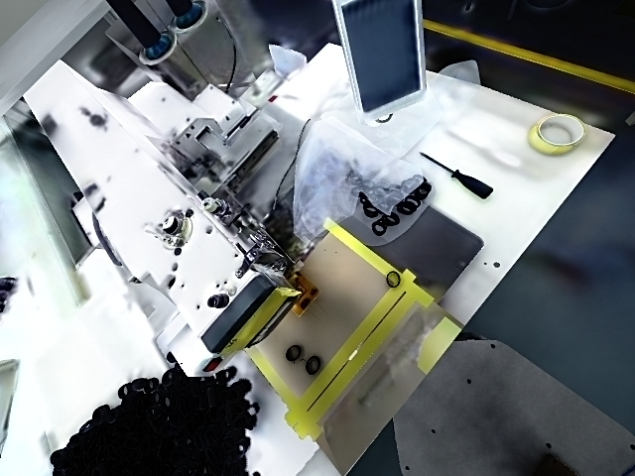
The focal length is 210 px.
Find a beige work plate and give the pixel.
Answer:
(358, 363)

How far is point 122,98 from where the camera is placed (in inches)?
27.52

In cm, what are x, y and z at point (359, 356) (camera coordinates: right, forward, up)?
(9.1, 45.1, -25.7)

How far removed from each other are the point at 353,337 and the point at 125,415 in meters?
0.628

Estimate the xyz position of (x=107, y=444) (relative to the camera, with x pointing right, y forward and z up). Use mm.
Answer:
(-505, 501, -498)

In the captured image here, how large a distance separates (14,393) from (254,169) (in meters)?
1.134

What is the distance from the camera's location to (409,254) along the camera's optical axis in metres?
0.483

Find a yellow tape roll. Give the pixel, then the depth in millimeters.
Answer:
(574, 122), 459 millimeters

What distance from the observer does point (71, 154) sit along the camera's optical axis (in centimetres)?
44.1

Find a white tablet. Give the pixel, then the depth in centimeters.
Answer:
(380, 25), 38.6 centimeters

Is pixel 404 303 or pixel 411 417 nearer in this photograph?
pixel 404 303

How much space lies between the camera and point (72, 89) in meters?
0.516

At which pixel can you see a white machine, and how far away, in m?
(218,275), 0.281 m

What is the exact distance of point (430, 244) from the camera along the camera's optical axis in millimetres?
478

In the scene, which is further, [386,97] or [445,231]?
[445,231]

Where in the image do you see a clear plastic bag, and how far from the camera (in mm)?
(354,167), 503 mm

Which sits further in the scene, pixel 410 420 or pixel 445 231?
pixel 410 420

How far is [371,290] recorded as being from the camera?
1.579 feet

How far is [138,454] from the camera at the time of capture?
0.484 meters

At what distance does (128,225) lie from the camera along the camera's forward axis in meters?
0.344

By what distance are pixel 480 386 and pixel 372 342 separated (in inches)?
20.42

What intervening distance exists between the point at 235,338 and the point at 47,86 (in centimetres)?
86.0
